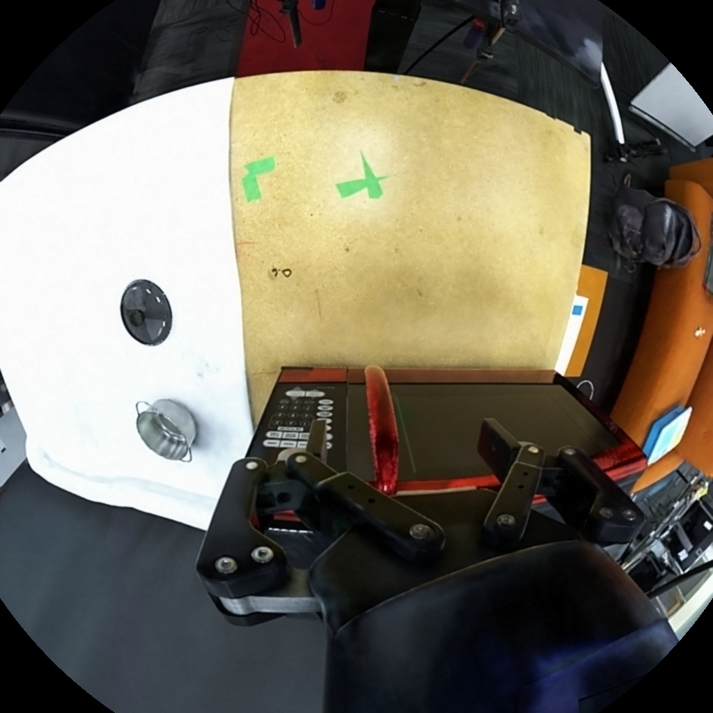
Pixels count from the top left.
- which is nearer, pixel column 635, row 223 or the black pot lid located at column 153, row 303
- The black pot lid located at column 153, row 303.
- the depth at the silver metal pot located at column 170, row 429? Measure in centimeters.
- 53.3 centimeters.
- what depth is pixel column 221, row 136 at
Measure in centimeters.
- 31.5 centimeters.
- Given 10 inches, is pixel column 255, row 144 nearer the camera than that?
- No.
